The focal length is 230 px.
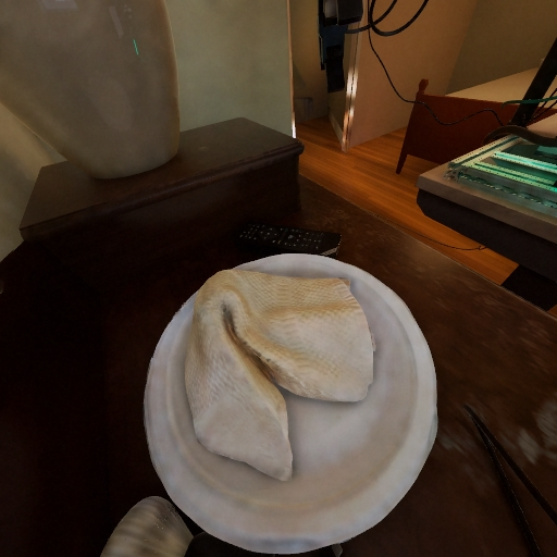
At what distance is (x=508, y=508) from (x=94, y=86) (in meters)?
0.49

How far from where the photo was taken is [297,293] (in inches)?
9.84

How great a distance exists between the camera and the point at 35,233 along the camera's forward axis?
25.3cm

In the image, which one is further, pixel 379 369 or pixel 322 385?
pixel 379 369

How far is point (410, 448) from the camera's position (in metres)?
0.15

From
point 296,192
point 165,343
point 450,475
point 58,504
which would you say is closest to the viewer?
point 58,504

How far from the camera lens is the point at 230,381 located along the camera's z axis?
162 mm

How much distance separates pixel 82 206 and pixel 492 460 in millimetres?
462

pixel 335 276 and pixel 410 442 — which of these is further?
pixel 335 276

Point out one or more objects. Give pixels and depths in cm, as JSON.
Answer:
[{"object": "black cable", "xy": [510, 461], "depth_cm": 11.8}, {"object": "plate", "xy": [335, 444], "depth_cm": 17.4}, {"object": "cream cloth", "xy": [271, 324], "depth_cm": 20.7}]

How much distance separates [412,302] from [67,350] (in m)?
0.38

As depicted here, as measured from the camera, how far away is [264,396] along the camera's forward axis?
164 mm

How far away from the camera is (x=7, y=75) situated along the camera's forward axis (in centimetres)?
21.0

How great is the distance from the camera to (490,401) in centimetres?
20.4

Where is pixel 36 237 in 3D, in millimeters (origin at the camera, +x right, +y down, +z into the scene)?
(-268, -45, 255)

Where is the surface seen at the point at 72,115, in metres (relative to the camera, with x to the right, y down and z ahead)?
(-0.216, -0.170, 0.241)

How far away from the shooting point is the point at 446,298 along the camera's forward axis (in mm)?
280

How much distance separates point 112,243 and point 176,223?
8.5cm
